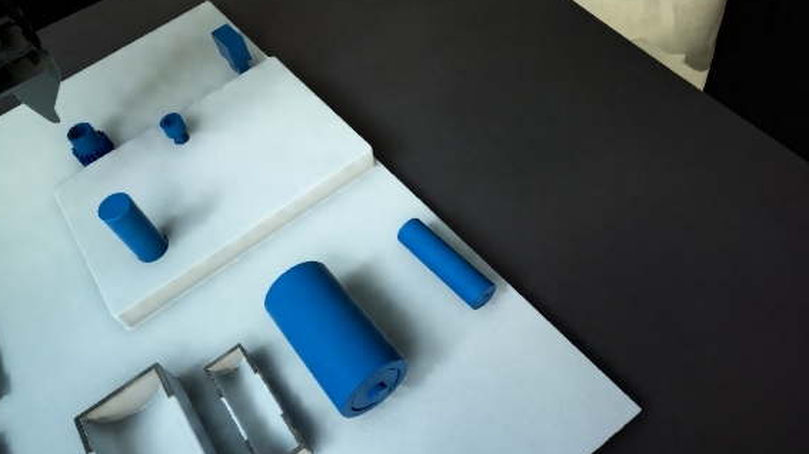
Q1. Check the length of the large blue cylinder at (302, 299).
(A) 2.5 inches
(B) 4.4 inches
A1. A

Q2. Find the true width of the large blue cylinder at (302, 299).
(A) 0.3 inches
(B) 0.7 inches
(C) 1.2 inches
A2. C

Q3. i need the depth for the thin blue cylinder at (445, 264)
(A) 4.8 inches
(B) 9.5 inches
A3. B

